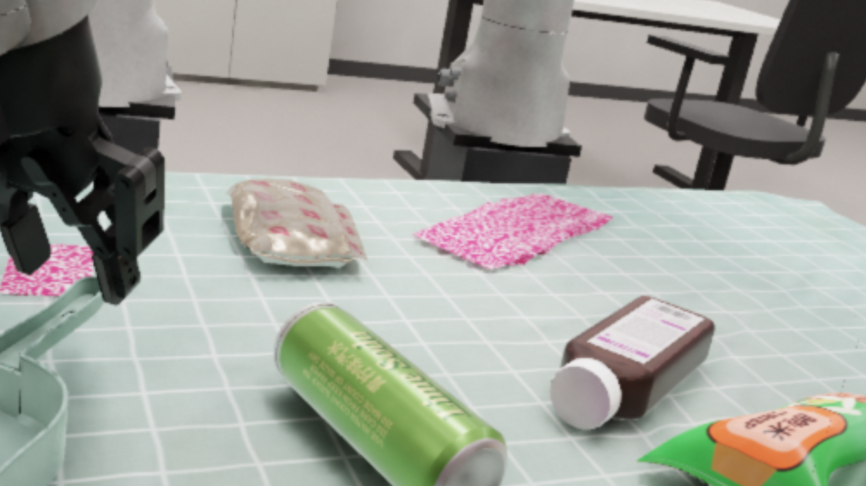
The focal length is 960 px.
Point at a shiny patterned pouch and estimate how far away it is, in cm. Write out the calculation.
Position in the image: (312, 223)
Opposite edges: (234, 220), (354, 224)
Span in pixels = √((354 − 234)² + (224 − 220)²) = 120 px
Real span ≈ 9.8 cm
Depth = focal length × real span ÷ span in pixels = 960 × 9.8 ÷ 120 = 78.4 cm
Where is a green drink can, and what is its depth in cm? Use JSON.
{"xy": [439, 481], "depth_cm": 44.8}
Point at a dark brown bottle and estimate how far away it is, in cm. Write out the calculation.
Position in the image: (650, 360)
Opposite edges: (609, 315), (675, 387)
Span in pixels = √((675 − 609)² + (387 − 315)²) = 98 px
Real span ≈ 6.5 cm
Depth = focal length × real span ÷ span in pixels = 960 × 6.5 ÷ 98 = 63.7 cm
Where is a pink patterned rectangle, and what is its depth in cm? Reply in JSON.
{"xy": [442, 236], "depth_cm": 84.3}
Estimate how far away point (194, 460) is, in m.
0.49
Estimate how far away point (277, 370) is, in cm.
58.7
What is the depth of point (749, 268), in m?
0.92
